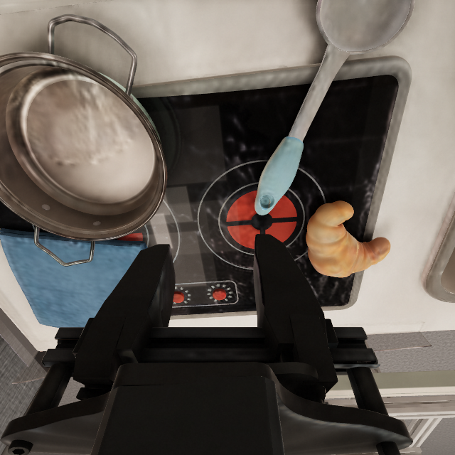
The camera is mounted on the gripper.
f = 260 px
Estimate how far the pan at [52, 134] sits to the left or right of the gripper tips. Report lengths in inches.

Maybe 3.8 in to the left.

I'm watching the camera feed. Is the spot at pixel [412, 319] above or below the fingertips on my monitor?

The spot at pixel [412, 319] appears below the fingertips in the picture.

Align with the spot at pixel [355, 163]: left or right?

Should be right.

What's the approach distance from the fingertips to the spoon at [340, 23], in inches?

3.1 in along the approach axis.

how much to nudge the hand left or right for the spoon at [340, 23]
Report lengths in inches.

It comes to 2.4 in to the right.

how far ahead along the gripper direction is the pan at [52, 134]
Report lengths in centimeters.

7.3 cm in the pointing direction.

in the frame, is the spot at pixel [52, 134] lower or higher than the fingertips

In the frame, the spot at pixel [52, 134] appears higher than the fingertips.

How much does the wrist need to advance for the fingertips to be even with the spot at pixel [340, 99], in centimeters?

About 7.5 cm along the axis.

